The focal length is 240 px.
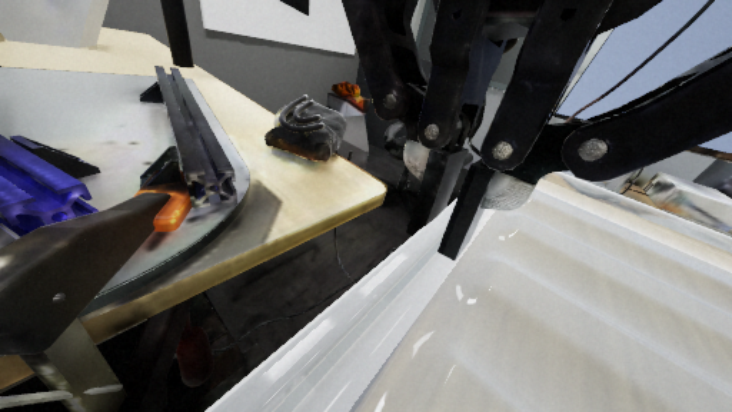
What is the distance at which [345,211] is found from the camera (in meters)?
0.210

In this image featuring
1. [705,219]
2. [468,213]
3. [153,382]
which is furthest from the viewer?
[705,219]

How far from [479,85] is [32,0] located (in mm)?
682

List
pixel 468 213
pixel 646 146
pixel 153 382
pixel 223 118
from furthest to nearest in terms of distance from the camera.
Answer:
pixel 223 118, pixel 153 382, pixel 468 213, pixel 646 146

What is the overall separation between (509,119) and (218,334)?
85.6cm

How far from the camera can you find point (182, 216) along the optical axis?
0.142m

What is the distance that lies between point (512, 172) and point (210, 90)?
0.474m

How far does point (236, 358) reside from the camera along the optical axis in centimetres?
71.8

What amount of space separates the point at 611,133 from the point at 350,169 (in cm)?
23.4

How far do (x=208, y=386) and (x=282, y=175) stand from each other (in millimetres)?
762

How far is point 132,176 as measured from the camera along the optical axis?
0.164 metres

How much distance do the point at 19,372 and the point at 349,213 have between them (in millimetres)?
184

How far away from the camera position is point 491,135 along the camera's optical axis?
0.220ft

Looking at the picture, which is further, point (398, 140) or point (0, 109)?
point (398, 140)

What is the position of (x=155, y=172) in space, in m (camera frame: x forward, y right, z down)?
(0.159, -0.142, -0.023)

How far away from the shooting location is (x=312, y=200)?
208 mm

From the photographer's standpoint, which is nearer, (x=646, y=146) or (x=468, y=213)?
(x=646, y=146)

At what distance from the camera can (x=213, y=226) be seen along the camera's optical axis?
14.5 centimetres

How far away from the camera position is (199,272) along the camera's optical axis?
13.1cm

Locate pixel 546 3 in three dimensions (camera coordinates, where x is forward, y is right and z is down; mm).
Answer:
(49, 38, -42)

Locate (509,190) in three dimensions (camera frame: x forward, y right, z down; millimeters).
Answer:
(74, 45, -5)

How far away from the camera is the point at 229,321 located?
91.5cm
